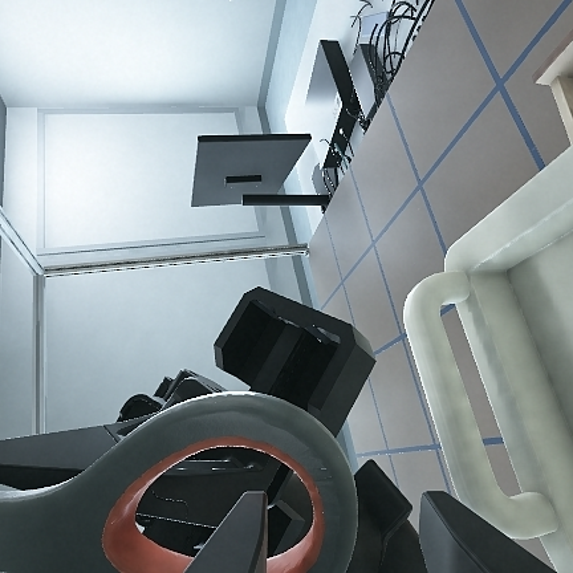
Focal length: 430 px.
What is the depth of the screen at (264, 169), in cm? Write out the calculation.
True size ≈ 46.9 cm
Edges: (193, 167), (338, 173)
Size in pixels = sqrt((338 - 193)^2 + (173 - 167)^2) = 145 px
Depth = focal length * true size / size in pixels = 430 * 46.9 / 145 = 139.1 cm
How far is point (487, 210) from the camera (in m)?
0.68
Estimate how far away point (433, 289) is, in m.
0.26
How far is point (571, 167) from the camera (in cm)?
19.6
